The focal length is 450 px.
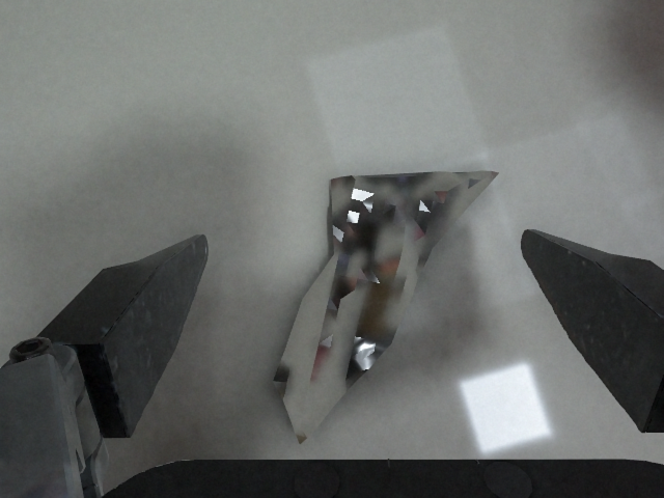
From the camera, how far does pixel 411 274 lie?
13.7cm

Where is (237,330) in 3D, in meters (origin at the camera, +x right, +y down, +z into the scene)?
(-0.031, 0.027, 0.150)

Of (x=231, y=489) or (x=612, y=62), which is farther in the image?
(x=612, y=62)

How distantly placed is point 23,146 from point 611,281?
181 mm

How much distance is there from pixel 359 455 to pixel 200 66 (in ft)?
0.468

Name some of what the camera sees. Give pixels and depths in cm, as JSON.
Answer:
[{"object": "silver foil wrapper", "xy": [354, 291], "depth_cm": 13.5}]

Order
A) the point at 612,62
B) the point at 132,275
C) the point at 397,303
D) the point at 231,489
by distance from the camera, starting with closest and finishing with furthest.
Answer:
the point at 231,489, the point at 132,275, the point at 397,303, the point at 612,62

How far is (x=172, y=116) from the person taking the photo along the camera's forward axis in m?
0.159

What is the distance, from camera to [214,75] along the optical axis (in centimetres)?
16.0

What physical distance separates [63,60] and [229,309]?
10.7 cm

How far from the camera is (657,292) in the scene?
82 mm

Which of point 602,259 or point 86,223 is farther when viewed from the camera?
point 86,223

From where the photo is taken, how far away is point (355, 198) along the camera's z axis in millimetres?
143

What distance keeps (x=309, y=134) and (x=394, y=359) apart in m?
0.081

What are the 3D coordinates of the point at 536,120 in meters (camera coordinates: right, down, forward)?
(0.071, -0.044, 0.157)

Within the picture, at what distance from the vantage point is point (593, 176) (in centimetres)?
15.4

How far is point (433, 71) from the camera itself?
0.159 m

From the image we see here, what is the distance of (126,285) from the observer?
88 millimetres
